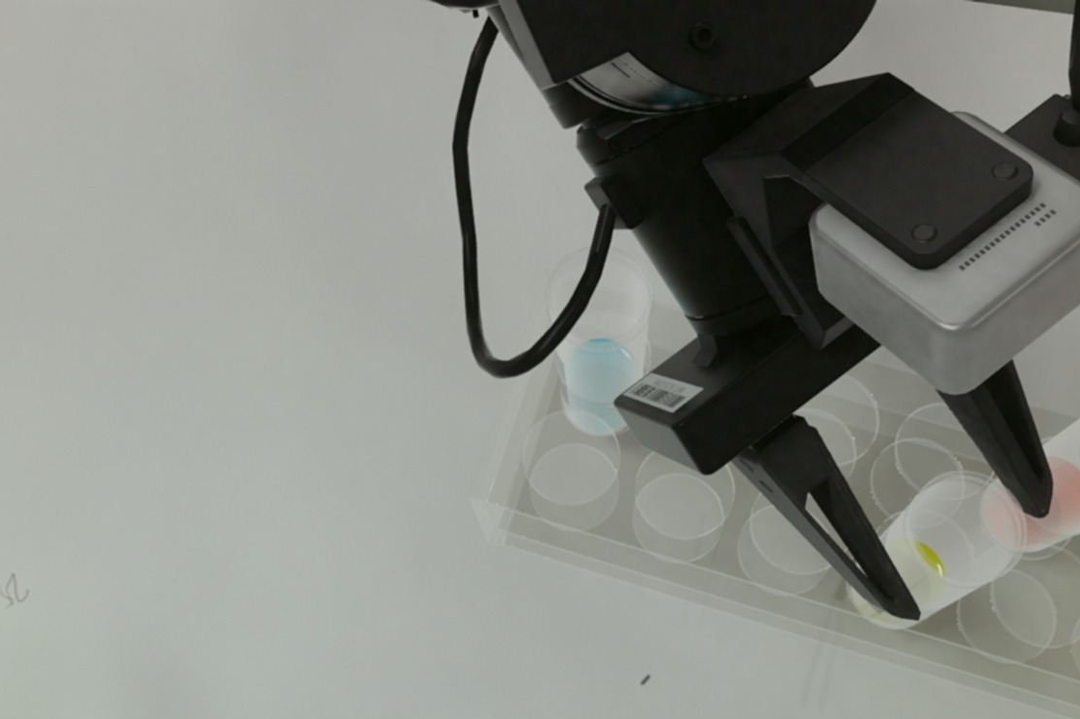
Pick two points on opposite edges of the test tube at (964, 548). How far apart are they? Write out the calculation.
Actual size ≈ 3.1 cm
Opposite edges: (926, 481), (986, 585)
Apparent size = √((986 - 926)² + (585 - 481)²) = 120 px
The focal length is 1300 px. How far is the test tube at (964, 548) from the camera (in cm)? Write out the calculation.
Depth = focal length × actual size / apparent size = 1300 × 3.1 / 120 = 33.6 cm
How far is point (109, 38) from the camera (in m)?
0.556
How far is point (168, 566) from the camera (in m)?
0.481
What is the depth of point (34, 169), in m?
0.539
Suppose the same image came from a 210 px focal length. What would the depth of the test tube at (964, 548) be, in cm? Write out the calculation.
Depth = focal length × actual size / apparent size = 210 × 3.1 / 120 = 5.4 cm
